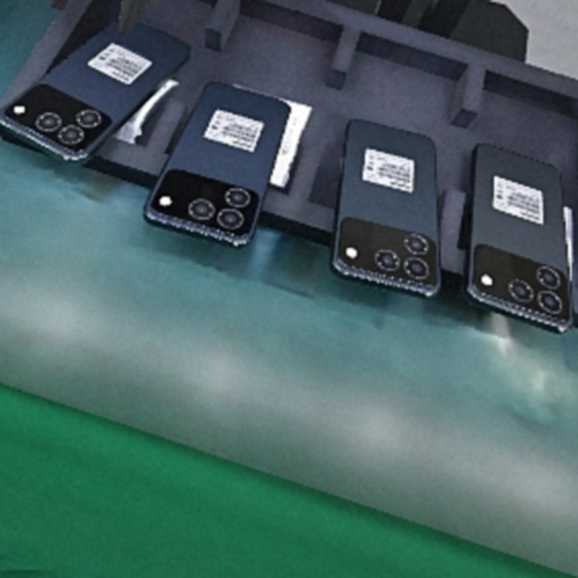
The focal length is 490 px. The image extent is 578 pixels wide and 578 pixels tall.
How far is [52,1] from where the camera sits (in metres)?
0.29

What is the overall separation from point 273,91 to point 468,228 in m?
0.20

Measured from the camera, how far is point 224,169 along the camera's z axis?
35.0 cm

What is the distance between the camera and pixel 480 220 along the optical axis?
1.227 ft

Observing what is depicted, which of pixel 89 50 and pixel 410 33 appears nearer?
pixel 89 50

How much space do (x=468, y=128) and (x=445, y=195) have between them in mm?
95

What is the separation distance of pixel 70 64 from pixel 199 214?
0.18m

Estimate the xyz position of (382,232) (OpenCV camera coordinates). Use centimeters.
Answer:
(6.7, -4.8, 34.9)

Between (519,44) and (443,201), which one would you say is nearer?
(443,201)

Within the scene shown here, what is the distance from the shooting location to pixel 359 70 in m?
0.43

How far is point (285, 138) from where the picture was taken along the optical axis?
0.40 metres

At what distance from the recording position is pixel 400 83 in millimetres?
430

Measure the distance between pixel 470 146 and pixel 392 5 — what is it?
57.0cm

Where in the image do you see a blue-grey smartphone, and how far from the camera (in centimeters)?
(205, 167), 34.7 centimeters

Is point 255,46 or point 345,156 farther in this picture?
point 255,46

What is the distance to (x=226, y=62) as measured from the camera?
41.3cm

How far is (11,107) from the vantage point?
13.16 inches

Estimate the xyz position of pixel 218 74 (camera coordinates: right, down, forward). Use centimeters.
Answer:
(-6.2, -19.9, 40.9)
